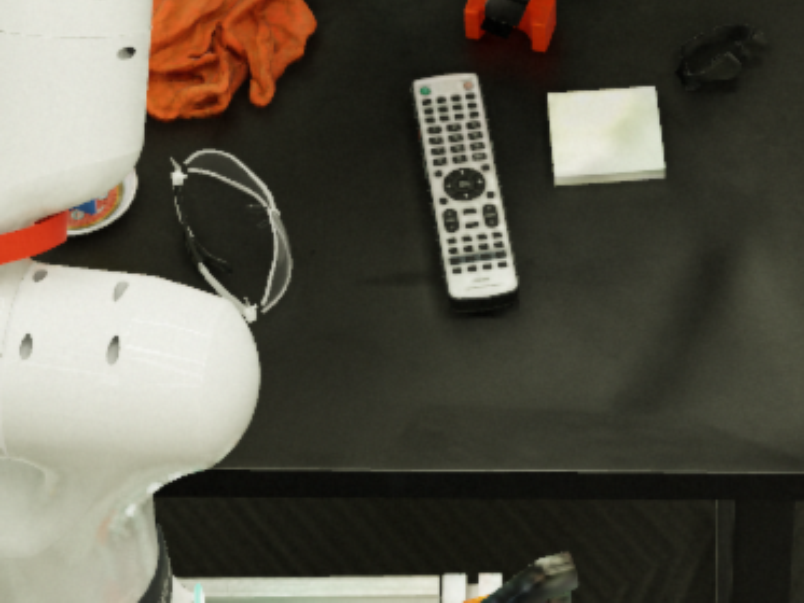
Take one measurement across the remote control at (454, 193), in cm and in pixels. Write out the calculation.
Actual size: about 4.9 cm
Edges: (429, 198), (499, 185)
Size in the image = sqrt((499 - 429)^2 + (198 - 185)^2) = 71 px
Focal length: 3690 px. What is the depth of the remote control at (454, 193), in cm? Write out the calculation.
Depth = focal length * actual size / size in the image = 3690 * 4.9 / 71 = 254.7 cm
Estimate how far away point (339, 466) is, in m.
2.42
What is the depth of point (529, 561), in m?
3.37
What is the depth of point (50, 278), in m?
2.02
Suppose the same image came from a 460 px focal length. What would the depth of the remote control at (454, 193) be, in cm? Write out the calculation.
Depth = focal length * actual size / size in the image = 460 * 4.9 / 71 = 31.7 cm
